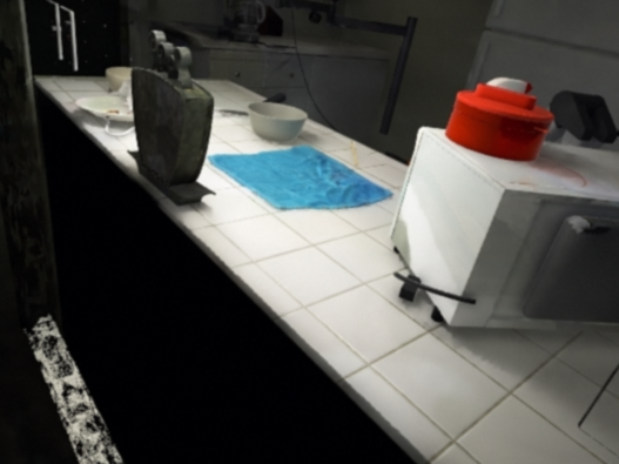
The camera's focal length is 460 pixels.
Query: Estimate how far from the lens the blue towel at [276, 172] is. Use millimeters.
Result: 928 mm
Query: Depth to the spot at [535, 372], please. Use millimeters.
Result: 531 mm
Query: between the red lidded container at [518, 134] and the dark metal clock at [175, 102] which is further from camera
Result: the dark metal clock
